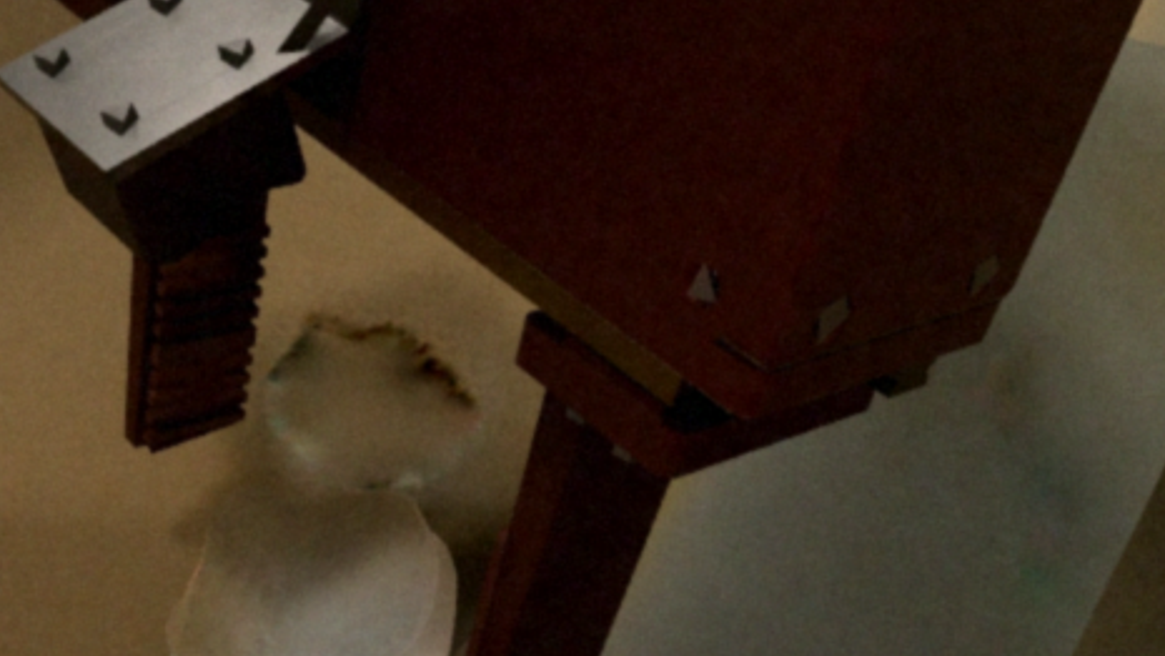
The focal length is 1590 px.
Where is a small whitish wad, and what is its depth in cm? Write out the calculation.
Position in the image: (344, 629)
Edge pixels: (168, 633), (453, 633)
Apparent size = 453 - 168 = 285 px
Real size ~ 4.7 cm
Distance = focal length * real size / apparent size = 1590 * 4.7 / 285 = 26.2 cm
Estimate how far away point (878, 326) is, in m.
0.163
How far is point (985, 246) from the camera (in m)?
0.169
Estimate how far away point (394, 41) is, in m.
0.183
